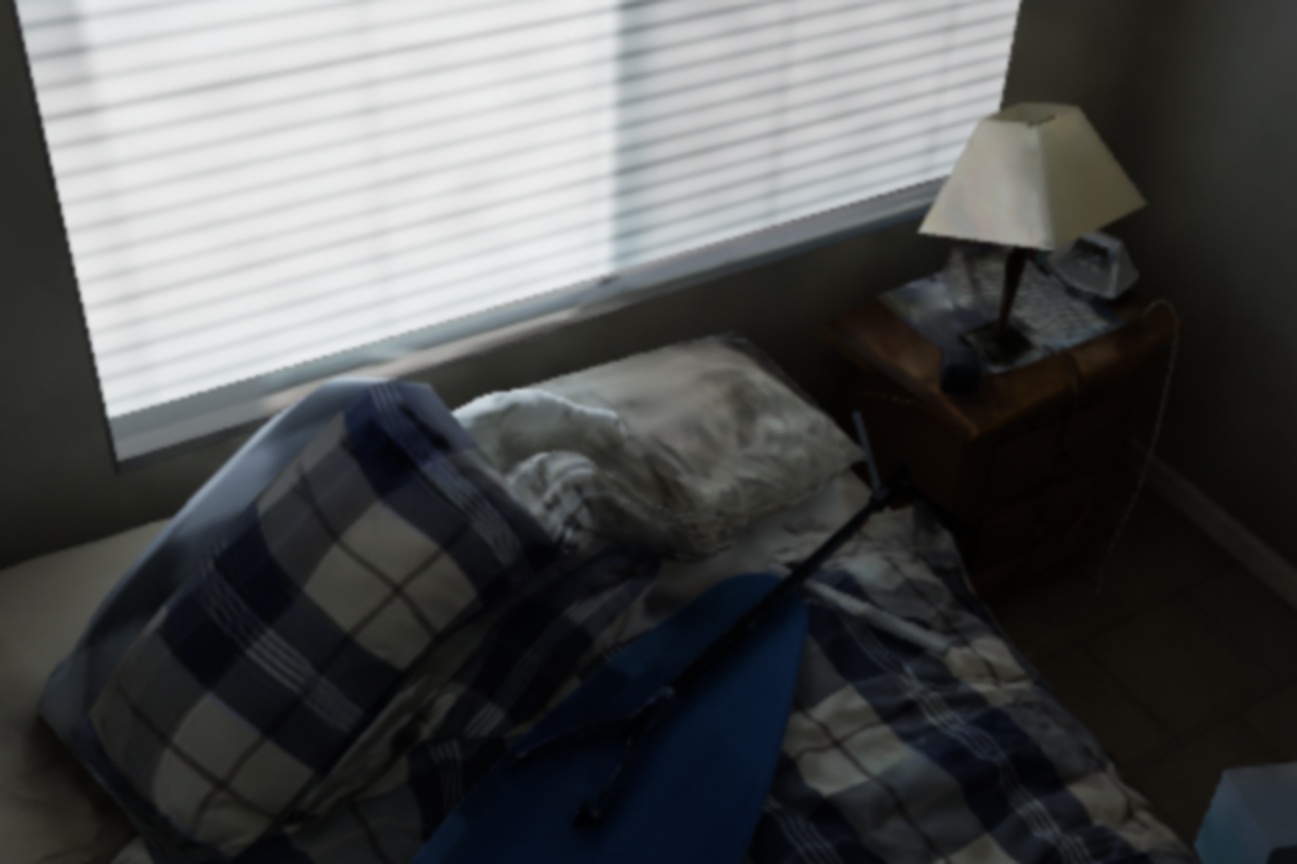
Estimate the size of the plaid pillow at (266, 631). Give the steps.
Real size ≈ 62.6 cm
Edges: (103, 786), (472, 437)
Size in pixels = √((472 − 103)² + (786 − 437)²) = 508 px
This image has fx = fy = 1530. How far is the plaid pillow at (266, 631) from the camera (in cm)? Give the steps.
Depth = focal length × real size / size in pixels = 1530 × 62.6 / 508 = 188.5 cm
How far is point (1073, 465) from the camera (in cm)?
312.7
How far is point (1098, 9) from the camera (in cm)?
316.1
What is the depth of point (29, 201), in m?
2.052
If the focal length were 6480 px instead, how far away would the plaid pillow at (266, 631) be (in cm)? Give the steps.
Depth = focal length × real size / size in pixels = 6480 × 62.6 / 508 = 798.5 cm
